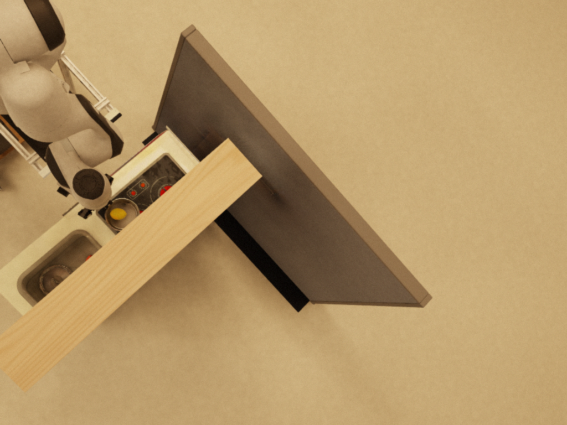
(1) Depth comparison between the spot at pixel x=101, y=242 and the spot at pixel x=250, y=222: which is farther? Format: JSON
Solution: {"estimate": "spot at pixel x=250, y=222"}
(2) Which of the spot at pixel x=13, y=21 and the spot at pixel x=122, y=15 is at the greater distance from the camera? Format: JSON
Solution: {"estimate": "spot at pixel x=122, y=15"}
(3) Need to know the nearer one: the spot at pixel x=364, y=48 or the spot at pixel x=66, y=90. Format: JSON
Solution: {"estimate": "spot at pixel x=66, y=90"}
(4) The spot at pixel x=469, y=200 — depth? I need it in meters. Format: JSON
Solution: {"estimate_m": 2.72}
